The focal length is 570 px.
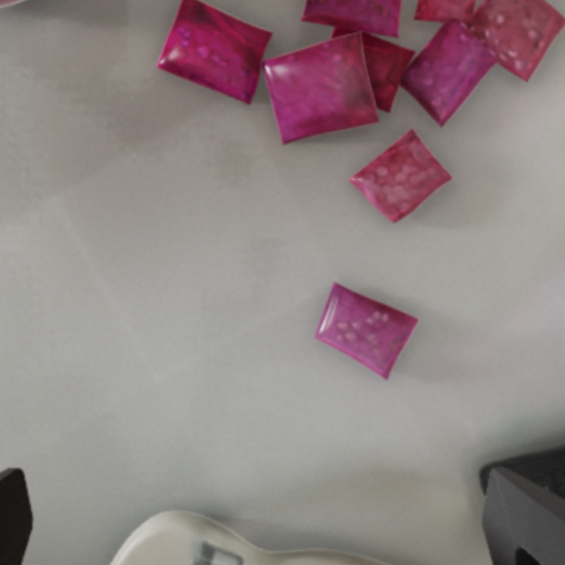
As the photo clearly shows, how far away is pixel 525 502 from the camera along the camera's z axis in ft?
0.310

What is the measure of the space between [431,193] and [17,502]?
0.886 ft

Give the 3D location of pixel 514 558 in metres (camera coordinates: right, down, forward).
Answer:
(0.040, 0.048, 0.098)

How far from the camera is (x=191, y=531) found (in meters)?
0.311

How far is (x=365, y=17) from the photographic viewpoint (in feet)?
1.001

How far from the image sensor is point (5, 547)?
0.326 feet

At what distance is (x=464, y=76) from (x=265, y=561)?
0.289 m

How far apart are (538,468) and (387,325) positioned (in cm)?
12.1

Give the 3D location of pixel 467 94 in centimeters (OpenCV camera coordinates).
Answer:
(10.0, -10.2, 31.8)

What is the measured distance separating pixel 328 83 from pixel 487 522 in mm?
249

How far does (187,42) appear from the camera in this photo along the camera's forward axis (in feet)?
1.024

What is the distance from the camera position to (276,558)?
0.322m

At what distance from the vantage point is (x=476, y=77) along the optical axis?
0.317 m

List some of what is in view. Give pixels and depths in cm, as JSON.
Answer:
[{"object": "red packet", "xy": [391, 180], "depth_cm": 31.8}, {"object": "magenta packet", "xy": [345, 3], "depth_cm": 30.5}]

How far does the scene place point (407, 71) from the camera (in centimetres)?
31.8
